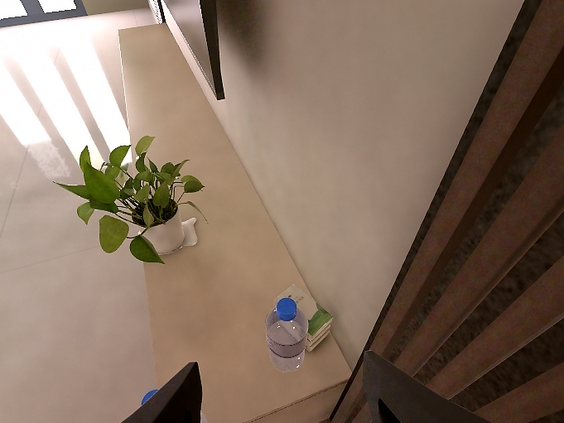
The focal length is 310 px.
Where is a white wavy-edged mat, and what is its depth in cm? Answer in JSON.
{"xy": [187, 240], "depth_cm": 79.3}
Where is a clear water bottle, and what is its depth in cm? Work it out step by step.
Location: (282, 354)
Opposite edges: (266, 338), (307, 338)
Span in pixels = 307 - 266 = 41 px
Physical span: about 6.3 cm
Distance from the camera = focal length * physical span / span in pixels = 310 * 6.3 / 41 = 47.6 cm
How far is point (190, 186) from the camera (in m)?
0.668
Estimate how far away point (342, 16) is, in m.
0.298
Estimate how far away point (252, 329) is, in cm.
62.6
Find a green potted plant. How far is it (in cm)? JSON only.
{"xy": [102, 192], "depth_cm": 59.0}
